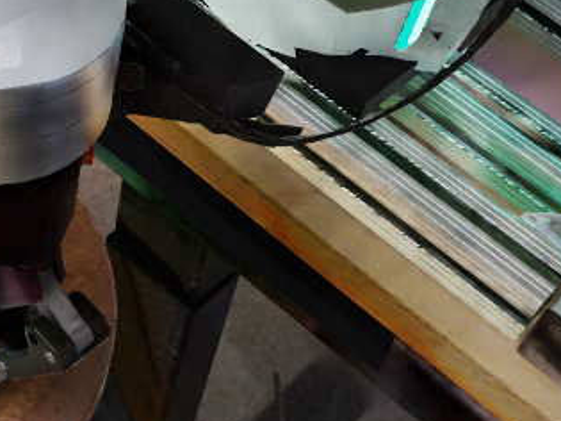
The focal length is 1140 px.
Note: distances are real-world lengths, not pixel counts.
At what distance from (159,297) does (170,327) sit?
0.03 metres

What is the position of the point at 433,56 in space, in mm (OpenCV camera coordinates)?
(82, -83, 622)

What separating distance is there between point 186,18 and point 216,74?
0.118 feet

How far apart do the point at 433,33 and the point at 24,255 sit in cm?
30.8

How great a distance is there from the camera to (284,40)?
60.7cm

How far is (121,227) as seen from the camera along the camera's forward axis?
2.459ft

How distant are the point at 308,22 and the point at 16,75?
0.29 metres

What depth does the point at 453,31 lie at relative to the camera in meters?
0.64

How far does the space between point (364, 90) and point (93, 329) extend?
0.725 ft

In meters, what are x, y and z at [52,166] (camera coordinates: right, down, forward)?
(-0.075, -0.014, 0.374)

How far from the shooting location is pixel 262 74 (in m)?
0.43

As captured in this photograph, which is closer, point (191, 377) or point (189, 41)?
point (189, 41)

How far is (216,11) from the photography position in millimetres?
618

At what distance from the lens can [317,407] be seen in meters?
1.50

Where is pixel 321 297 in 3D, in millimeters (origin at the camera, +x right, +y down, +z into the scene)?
(22, 47, 622)

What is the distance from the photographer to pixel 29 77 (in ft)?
1.10

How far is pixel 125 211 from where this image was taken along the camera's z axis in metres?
0.73

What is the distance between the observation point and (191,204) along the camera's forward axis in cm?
65.2

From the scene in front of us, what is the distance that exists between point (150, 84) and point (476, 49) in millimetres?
121
